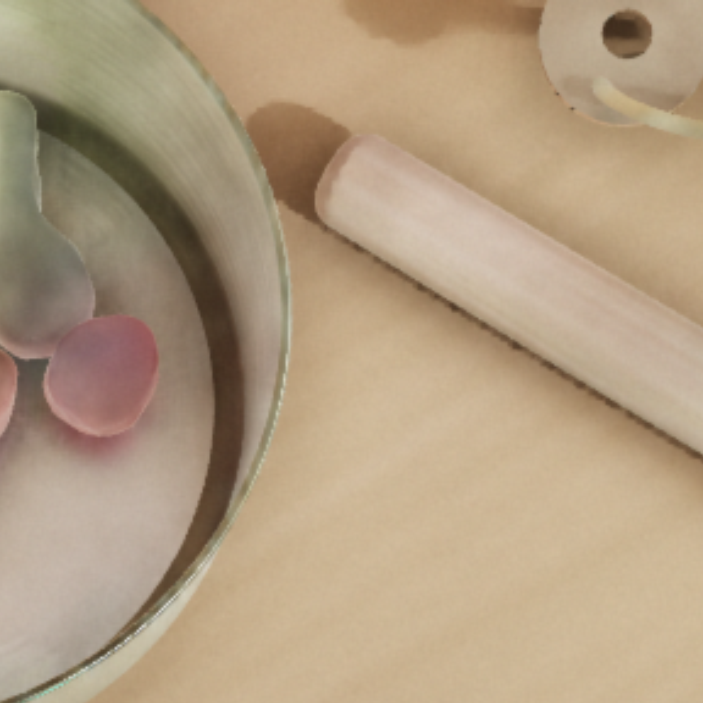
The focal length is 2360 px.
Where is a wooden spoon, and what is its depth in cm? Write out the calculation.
Pixel: (501, 272)
Opposite edges: (592, 388), (647, 295)
Span in the image = √((647 - 592)² + (388 - 295)²) = 108 px
Physical span ≈ 1.2 cm
Distance from the camera = focal length · physical span / span in the image = 2360 · 1.2 / 108 = 26.2 cm
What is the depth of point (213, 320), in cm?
27.3
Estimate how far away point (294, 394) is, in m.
0.27
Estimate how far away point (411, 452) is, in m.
0.27
